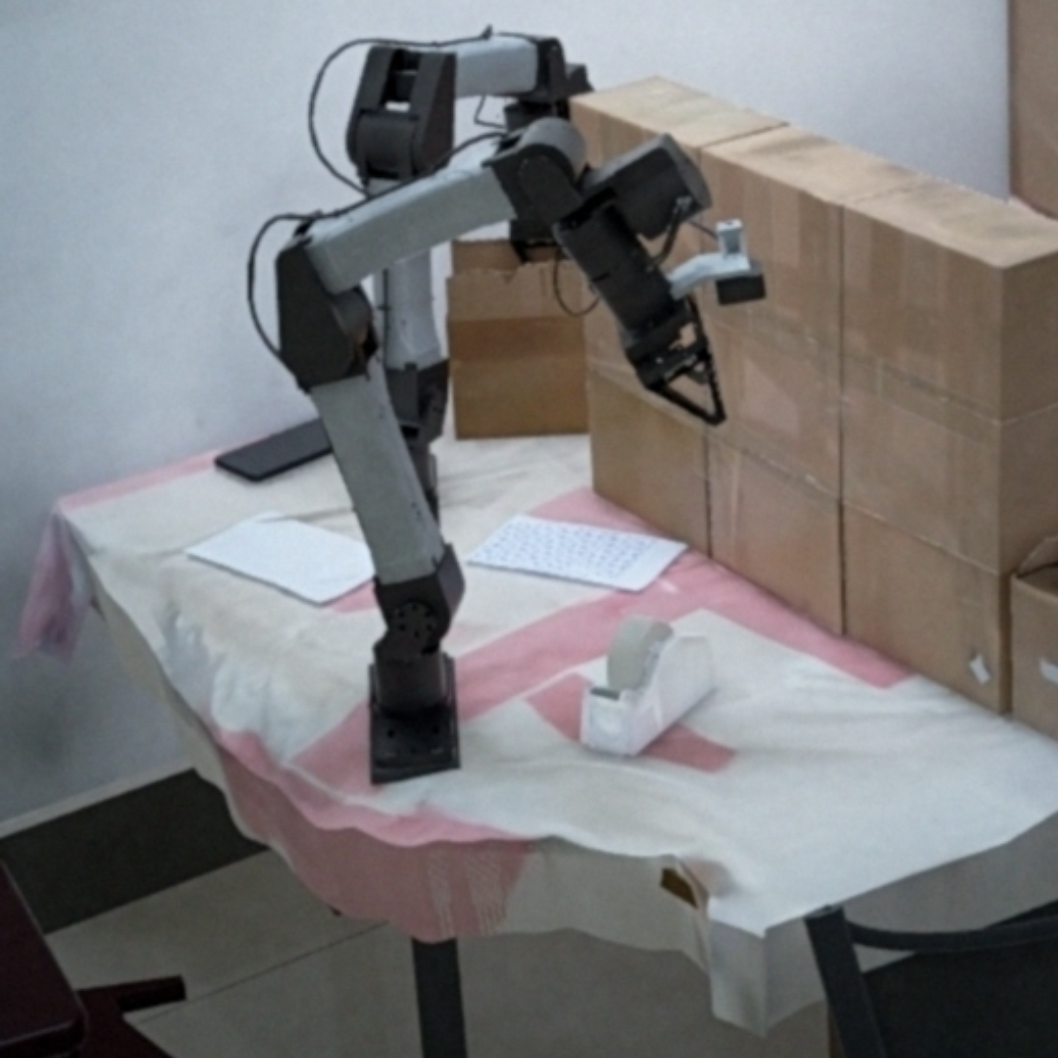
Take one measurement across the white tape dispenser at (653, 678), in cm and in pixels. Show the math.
Real size ≈ 12.4 cm
Endpoints: (614, 753), (678, 633)
Size in pixels = √((678 - 614)² + (753 - 633)²) = 136 px
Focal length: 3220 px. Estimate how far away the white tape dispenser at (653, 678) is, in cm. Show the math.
Depth = focal length × real size / size in pixels = 3220 × 12.4 / 136 = 293.6 cm
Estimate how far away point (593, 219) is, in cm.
266.0
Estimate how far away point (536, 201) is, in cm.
264.7
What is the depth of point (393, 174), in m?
3.230
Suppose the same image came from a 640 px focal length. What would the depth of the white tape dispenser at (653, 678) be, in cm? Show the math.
Depth = focal length × real size / size in pixels = 640 × 12.4 / 136 = 58.4 cm
